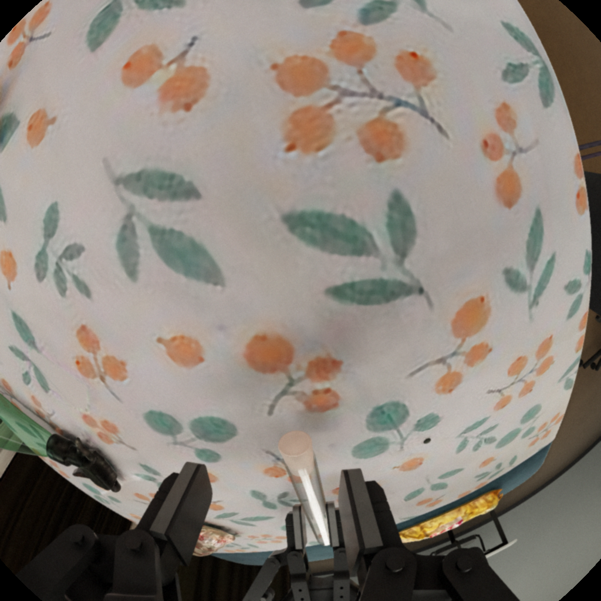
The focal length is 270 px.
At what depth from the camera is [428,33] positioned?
0.07 metres

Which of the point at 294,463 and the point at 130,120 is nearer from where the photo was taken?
the point at 130,120

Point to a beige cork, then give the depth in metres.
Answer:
(291, 453), 0.132 metres

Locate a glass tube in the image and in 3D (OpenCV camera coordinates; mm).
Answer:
[311,491], at (7, 125, 149)

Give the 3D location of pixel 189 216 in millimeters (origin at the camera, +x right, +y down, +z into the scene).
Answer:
(-50, -38, 113)

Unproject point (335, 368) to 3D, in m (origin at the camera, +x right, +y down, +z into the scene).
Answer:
(0.020, 0.039, 0.152)

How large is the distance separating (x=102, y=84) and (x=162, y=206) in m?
0.08

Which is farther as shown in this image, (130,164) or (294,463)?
(294,463)

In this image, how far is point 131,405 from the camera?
0.16 m

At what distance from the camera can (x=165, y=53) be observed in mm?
77

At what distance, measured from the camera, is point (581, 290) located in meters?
0.14

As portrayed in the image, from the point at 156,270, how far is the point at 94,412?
0.16 metres

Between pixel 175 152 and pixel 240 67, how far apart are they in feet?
0.16

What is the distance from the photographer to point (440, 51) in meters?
0.08

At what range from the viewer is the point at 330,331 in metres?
0.14

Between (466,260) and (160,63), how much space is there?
0.596 feet

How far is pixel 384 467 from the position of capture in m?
0.21

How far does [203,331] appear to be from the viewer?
0.454 feet

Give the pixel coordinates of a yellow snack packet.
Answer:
[458, 514]

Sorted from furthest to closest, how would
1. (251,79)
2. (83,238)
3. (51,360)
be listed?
(51,360)
(83,238)
(251,79)
